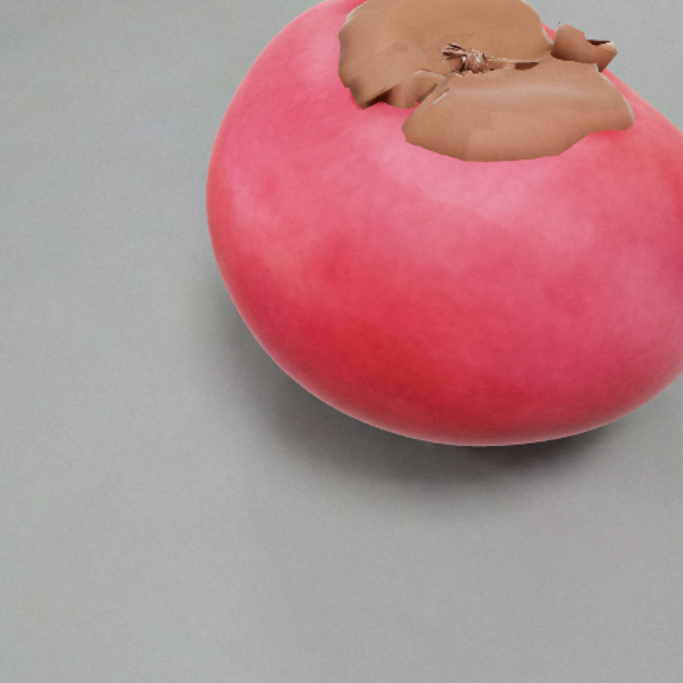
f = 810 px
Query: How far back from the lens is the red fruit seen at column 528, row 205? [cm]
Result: 10.1 cm
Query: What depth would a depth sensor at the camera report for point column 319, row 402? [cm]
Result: 16.0 cm
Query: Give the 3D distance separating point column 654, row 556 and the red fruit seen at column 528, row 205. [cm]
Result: 7.3 cm
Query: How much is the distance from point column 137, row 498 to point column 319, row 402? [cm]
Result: 4.0 cm
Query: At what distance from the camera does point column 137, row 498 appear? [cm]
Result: 14.8 cm
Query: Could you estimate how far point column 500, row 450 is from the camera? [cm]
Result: 15.4 cm
